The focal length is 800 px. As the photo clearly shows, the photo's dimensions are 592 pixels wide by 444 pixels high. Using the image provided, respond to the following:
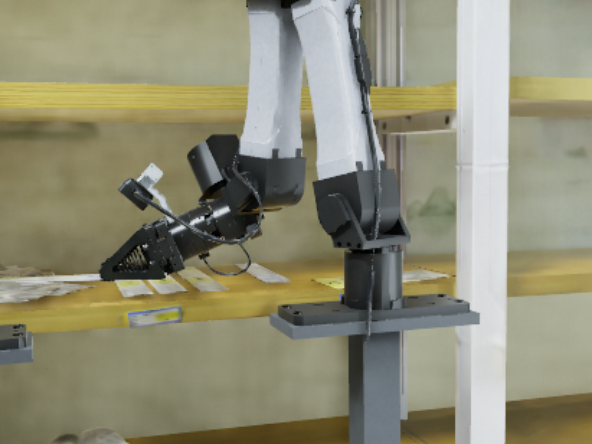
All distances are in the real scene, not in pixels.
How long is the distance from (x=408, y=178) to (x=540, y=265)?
11.39 inches

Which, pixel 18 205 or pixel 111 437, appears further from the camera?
pixel 18 205

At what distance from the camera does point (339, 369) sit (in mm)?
1422

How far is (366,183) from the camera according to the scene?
0.842 metres

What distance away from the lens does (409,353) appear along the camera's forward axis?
1464 millimetres

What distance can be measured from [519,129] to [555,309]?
0.350 metres

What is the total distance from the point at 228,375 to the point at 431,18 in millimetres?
715

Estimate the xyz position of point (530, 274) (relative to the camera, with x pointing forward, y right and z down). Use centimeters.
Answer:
(116.4, 33.3, 7.5)

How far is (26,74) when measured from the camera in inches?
48.06

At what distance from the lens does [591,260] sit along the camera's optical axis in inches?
52.63

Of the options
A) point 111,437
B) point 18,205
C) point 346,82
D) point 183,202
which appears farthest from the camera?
point 183,202

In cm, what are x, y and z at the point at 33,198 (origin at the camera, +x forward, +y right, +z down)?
(123.7, -41.2, -3.7)

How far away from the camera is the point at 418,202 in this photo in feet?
4.749

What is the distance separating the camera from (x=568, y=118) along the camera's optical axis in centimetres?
153.2

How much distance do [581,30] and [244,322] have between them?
823 millimetres

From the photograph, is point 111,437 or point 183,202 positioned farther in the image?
point 183,202

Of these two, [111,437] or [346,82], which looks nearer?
[346,82]

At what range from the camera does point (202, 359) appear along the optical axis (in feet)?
4.401

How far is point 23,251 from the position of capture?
1.237 meters

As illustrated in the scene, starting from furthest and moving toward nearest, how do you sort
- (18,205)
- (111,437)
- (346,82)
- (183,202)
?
(183,202)
(18,205)
(111,437)
(346,82)

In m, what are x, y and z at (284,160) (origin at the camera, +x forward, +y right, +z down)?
(0.941, -0.014, -0.071)

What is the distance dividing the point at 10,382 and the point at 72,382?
0.317 feet

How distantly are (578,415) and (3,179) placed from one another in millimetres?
1045
